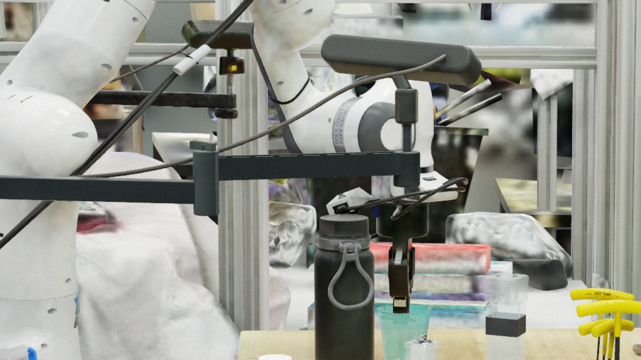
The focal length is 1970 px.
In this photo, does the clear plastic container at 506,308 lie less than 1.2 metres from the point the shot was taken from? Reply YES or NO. NO.
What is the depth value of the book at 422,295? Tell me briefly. The book at 422,295 sits 3.28 metres from the camera.
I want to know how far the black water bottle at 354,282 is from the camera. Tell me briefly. The z-distance from the camera to the black water bottle at 354,282 is 2.66 metres.
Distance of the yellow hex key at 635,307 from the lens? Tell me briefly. The z-distance from the camera to the yellow hex key at 635,307 is 2.44 metres.
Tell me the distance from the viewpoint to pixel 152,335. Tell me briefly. Measured from the camera, pixel 152,335 is 3.07 metres away.
